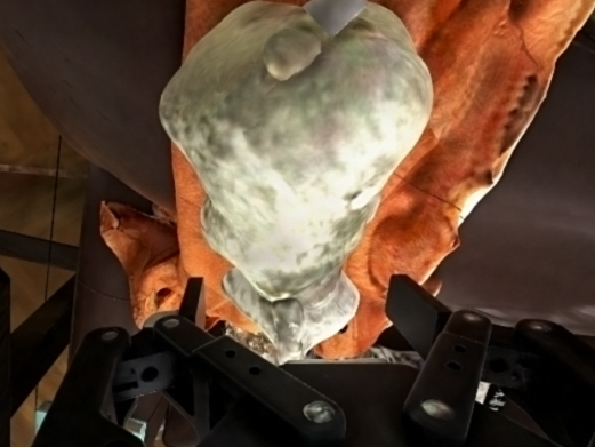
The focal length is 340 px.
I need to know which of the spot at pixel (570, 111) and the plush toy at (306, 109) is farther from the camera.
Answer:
The spot at pixel (570, 111)
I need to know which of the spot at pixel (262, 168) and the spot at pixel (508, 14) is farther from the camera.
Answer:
The spot at pixel (508, 14)
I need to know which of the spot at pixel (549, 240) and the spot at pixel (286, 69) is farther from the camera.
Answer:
The spot at pixel (549, 240)
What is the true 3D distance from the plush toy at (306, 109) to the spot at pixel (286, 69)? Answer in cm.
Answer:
1.3 cm
